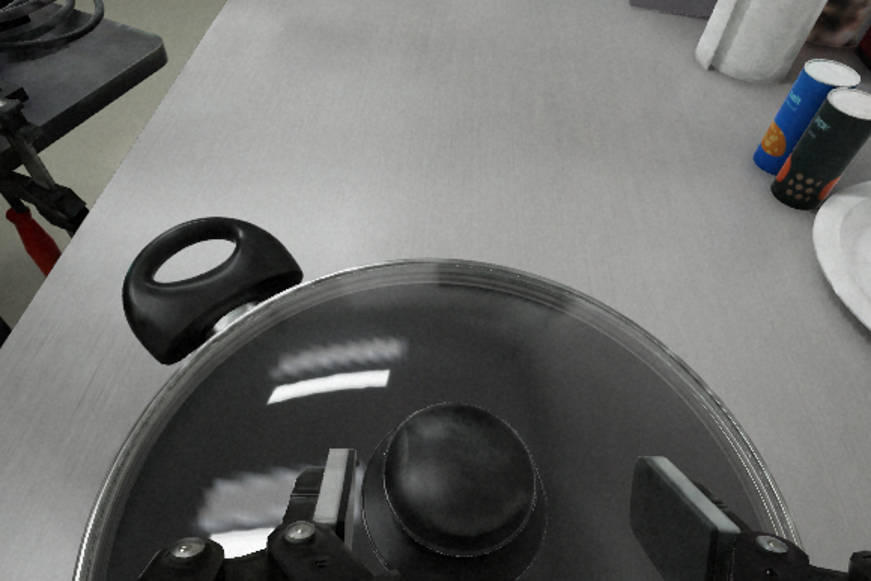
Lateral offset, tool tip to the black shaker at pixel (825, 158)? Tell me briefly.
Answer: 0.305m to the right, roughly.
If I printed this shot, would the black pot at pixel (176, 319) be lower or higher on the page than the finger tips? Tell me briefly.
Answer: In the shot, the black pot at pixel (176, 319) appears higher than the finger tips.
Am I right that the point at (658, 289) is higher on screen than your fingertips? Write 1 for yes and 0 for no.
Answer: 1.
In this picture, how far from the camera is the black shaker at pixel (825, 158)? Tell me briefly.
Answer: About 0.456m from the camera.
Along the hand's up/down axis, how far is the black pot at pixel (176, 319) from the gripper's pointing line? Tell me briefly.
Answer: 0.019m up relative to the gripper axis.
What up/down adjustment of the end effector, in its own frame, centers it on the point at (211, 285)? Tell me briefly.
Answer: Just 0.032m up.
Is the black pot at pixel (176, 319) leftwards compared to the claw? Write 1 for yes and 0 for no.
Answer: 1
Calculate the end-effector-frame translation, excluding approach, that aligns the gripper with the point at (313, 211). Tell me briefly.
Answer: Roughly 0.087m to the left and 0.058m up.
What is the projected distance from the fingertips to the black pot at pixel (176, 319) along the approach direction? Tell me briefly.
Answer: Around 0.111m to go.
